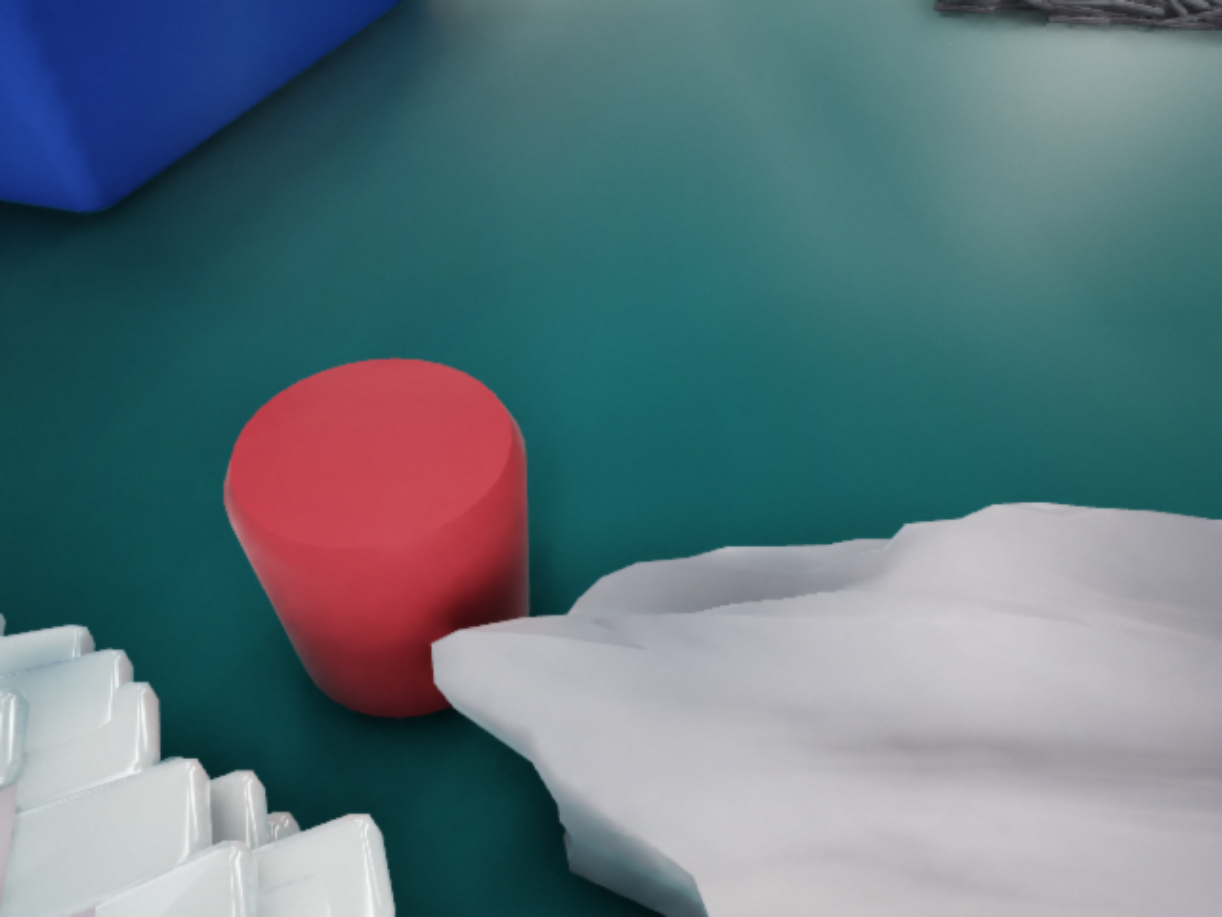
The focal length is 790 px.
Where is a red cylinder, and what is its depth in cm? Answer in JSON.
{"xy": [417, 505], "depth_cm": 10.7}
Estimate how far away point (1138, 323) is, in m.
0.23
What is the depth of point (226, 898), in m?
0.08
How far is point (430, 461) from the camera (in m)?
0.11
